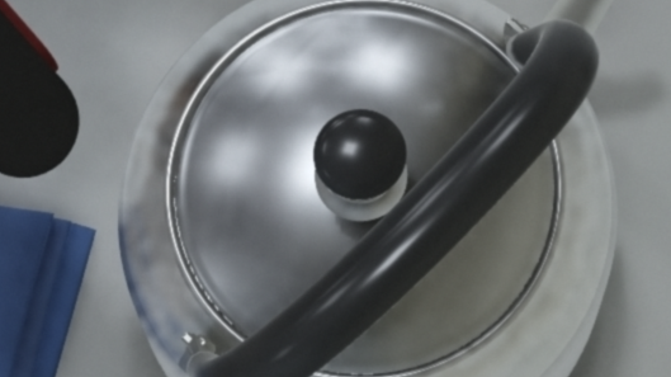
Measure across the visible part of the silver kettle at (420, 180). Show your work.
Physical size ≈ 14.6 cm
Edges: (130, 141), (617, 208)
Size in pixels = √((617 − 130)² + (208 − 141)²) = 492 px
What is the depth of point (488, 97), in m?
0.381
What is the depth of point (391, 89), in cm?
38.0
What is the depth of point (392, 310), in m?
0.373
